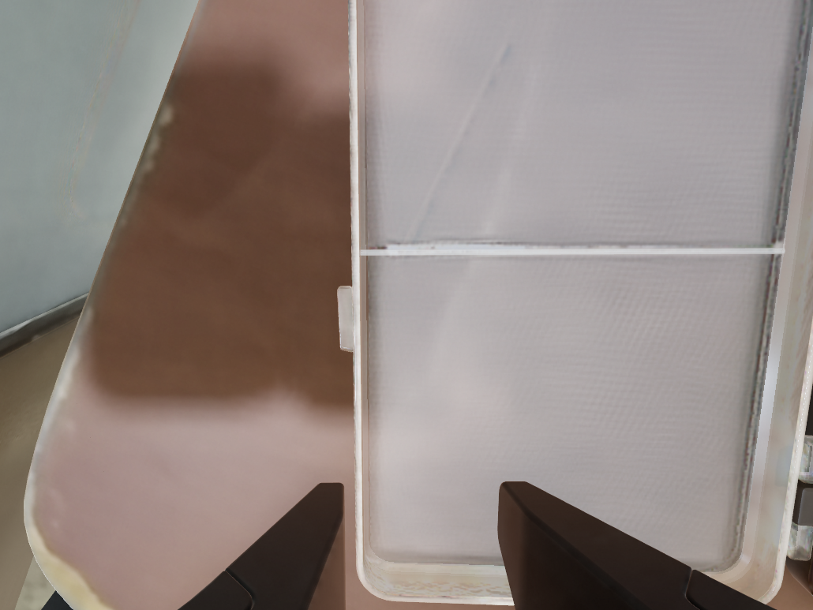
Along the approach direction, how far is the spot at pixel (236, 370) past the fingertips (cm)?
3.4 centimetres
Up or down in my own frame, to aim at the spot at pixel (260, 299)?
Up
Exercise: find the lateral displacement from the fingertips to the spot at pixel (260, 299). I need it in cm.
3.0 centimetres to the left
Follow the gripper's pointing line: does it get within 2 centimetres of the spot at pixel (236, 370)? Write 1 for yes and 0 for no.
0
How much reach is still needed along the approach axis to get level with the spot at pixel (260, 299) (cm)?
3.4 centimetres
